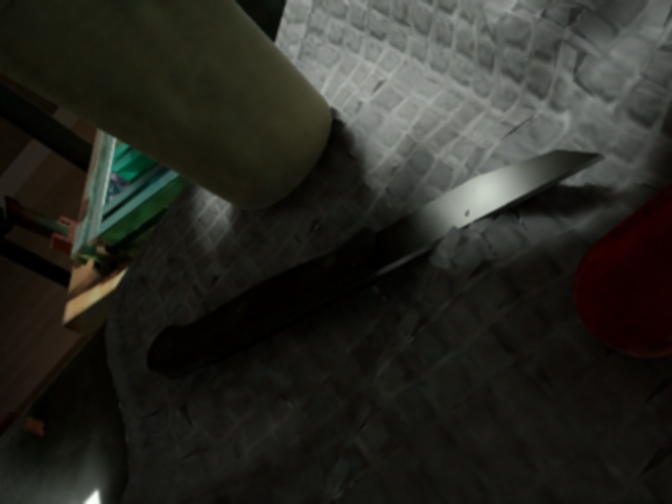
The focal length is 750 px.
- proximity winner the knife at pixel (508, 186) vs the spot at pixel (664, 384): The spot at pixel (664, 384).
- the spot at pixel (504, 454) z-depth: 16.4 cm.
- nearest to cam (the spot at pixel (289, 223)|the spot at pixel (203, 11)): The spot at pixel (203, 11).
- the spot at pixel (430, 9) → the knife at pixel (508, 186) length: 9.6 cm.
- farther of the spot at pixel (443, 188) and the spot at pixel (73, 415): The spot at pixel (73, 415).
